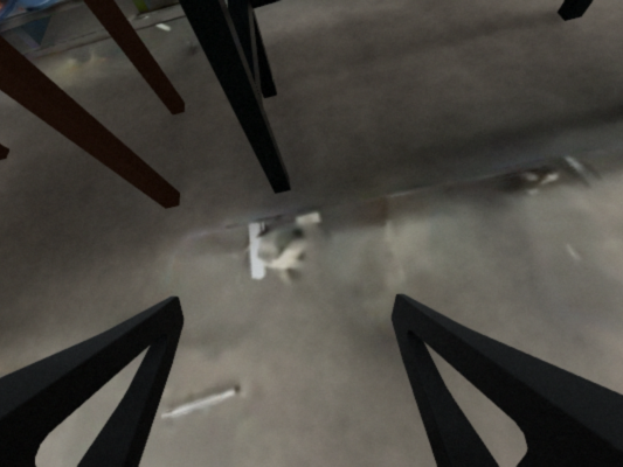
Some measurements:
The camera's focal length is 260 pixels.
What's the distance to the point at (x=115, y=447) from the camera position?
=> 7.3 cm
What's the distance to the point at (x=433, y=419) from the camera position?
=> 8.6 cm
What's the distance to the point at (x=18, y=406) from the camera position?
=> 4.3 cm
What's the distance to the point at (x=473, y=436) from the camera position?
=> 8.3 cm
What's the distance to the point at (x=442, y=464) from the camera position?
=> 8.2 cm
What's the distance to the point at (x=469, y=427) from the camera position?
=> 8.4 cm
